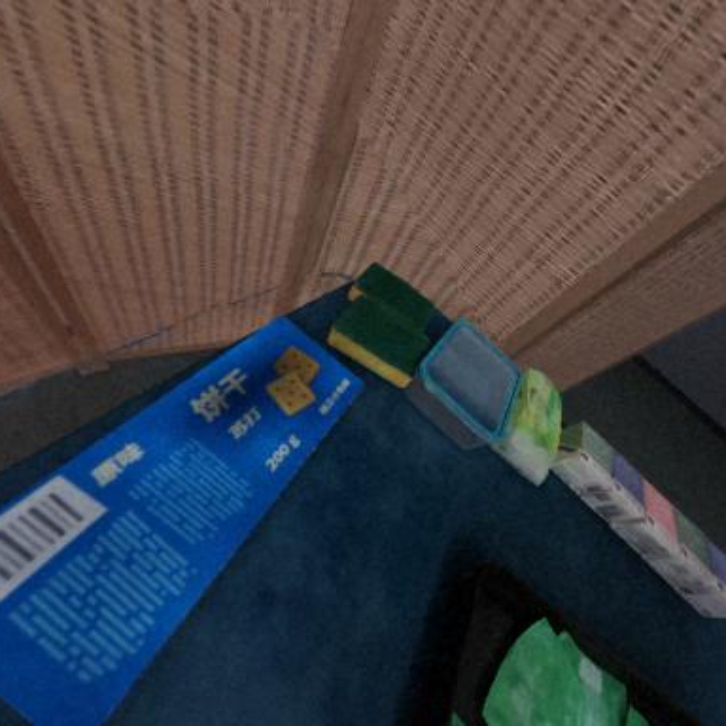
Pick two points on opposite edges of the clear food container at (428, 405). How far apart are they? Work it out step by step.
Actual size ≈ 10.1 cm
Edge pixels: (410, 381), (474, 447)
Size in pixels = √((474 - 410)² + (447 - 381)²) = 92 px
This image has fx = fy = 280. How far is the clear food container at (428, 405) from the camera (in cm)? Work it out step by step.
Depth = focal length × actual size / size in pixels = 280 × 10.1 / 92 = 30.7 cm
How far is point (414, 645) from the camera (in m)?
0.210
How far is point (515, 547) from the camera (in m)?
0.293
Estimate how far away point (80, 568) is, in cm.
12.7
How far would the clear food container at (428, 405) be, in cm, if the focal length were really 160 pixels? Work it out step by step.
Depth = focal length × actual size / size in pixels = 160 × 10.1 / 92 = 17.6 cm
